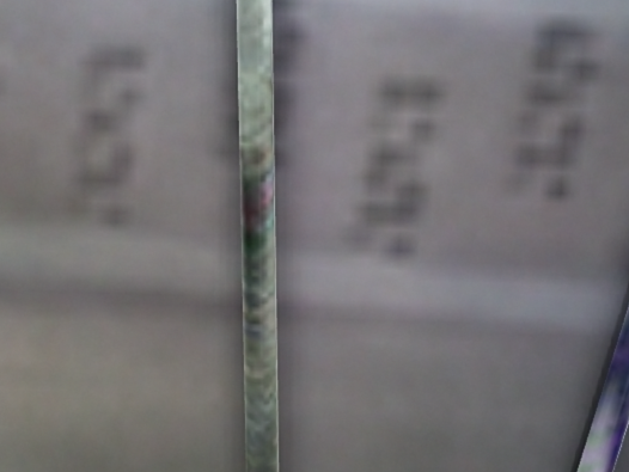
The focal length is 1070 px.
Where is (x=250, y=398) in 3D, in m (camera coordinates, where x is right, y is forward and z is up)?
(-0.009, 0.150, -0.023)

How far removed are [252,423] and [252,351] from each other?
0.41 inches

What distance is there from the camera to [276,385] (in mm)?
151

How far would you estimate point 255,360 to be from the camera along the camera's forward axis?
0.149 meters

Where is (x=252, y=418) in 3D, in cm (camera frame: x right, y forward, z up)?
(-0.9, 15.0, -2.6)

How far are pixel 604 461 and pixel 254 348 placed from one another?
0.172 feet

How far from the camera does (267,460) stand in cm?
15.1

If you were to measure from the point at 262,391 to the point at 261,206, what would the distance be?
0.086 ft

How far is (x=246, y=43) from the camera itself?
141 millimetres

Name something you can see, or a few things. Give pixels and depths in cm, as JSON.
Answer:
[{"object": "thin rod", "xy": [258, 145], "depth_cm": 14.3}]

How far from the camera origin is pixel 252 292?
0.482 feet

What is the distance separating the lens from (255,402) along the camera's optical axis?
150mm

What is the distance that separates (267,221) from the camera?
0.477ft

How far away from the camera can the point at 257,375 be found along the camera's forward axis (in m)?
0.149
